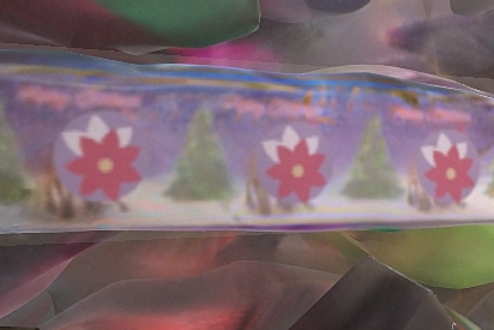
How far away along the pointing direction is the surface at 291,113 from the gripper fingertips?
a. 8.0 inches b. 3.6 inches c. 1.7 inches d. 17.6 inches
c.

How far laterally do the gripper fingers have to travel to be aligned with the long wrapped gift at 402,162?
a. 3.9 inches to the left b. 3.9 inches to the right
b.

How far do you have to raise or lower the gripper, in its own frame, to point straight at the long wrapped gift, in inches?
0.1 inches down.

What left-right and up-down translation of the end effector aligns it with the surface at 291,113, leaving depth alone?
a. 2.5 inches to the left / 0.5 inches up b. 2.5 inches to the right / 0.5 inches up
b.

